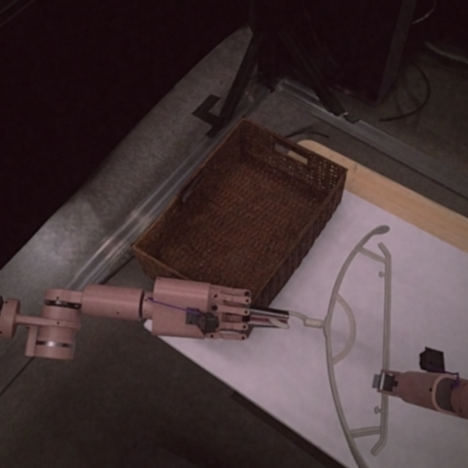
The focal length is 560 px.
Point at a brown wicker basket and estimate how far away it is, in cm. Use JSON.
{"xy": [251, 221], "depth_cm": 120.5}
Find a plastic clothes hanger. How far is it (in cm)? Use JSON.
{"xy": [338, 406], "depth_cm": 78.6}
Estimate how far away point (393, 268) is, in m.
1.148
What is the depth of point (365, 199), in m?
1.251
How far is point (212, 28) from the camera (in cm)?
229.5
